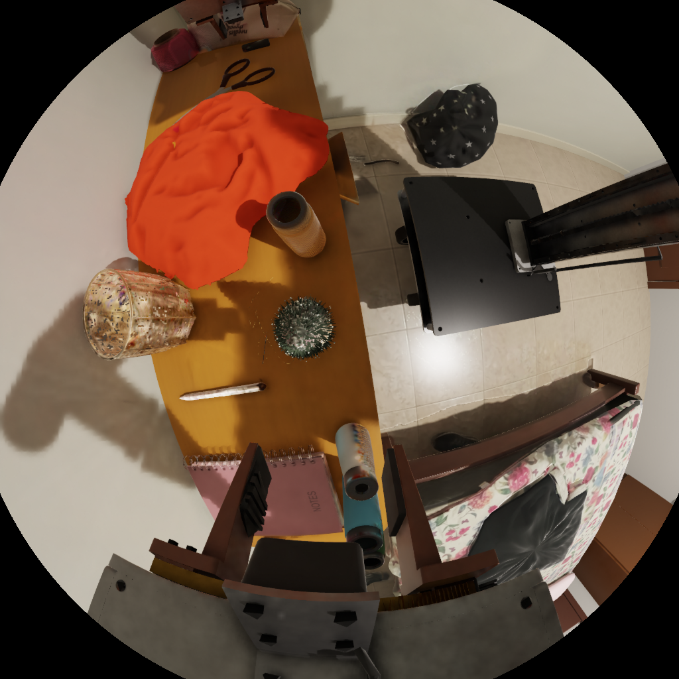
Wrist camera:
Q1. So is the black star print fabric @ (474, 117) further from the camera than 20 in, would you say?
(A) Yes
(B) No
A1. (A)

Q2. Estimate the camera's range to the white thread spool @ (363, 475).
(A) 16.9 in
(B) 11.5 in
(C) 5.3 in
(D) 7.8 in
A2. (D)

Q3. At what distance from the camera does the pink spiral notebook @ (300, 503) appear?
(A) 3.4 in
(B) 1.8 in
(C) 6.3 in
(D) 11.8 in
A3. (D)

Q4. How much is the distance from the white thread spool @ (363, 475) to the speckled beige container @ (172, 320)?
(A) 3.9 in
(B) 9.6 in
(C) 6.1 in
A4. (B)

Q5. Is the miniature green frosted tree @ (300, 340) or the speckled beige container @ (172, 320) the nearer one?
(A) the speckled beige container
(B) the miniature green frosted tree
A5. (B)

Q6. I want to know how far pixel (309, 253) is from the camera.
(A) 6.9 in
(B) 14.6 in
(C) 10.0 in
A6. (C)

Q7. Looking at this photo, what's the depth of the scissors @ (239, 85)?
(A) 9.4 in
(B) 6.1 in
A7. (A)

